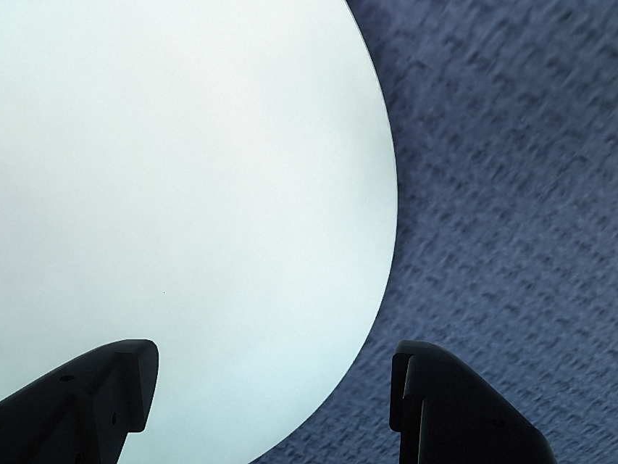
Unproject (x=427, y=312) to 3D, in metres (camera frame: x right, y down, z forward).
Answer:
(0.041, 0.028, 0.202)

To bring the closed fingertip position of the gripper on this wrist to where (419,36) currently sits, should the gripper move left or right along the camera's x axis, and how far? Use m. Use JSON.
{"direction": "right", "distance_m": 0.037}

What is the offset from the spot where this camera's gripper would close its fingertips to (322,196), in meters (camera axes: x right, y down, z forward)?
(0.012, -0.028, 0.082)

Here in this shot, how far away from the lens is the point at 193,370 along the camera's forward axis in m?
0.205

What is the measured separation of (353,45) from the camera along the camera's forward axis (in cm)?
13.3

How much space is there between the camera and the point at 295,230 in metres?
0.173

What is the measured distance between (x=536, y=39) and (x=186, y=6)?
0.091m

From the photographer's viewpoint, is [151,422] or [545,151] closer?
[545,151]

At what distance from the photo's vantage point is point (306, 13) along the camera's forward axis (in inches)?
5.17

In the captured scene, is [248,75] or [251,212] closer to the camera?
[248,75]

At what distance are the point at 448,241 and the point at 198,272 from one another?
0.265ft

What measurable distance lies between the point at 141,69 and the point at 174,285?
2.74 inches

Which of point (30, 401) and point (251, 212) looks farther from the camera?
point (251, 212)

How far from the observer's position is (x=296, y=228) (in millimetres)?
173

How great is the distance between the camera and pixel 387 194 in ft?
0.505

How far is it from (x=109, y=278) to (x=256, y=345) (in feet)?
0.174

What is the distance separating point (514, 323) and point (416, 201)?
65 millimetres

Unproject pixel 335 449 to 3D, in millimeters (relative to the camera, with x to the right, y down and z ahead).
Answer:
(11, 89, 237)

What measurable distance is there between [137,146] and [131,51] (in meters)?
0.026

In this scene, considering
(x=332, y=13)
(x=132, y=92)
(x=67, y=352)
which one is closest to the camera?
(x=332, y=13)

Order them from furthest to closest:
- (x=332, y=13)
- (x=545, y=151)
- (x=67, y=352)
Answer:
(x=67, y=352) → (x=545, y=151) → (x=332, y=13)

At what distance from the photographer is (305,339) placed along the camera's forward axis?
188mm

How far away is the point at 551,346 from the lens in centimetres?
21.5

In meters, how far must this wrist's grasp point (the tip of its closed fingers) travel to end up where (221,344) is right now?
0.122

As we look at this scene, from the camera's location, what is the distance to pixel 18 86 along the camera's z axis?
148mm

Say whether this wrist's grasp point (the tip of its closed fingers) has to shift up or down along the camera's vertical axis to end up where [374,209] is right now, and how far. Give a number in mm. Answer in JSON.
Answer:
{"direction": "up", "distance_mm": 24}

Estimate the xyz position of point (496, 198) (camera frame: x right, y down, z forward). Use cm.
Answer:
(5.8, -1.0, 18.0)
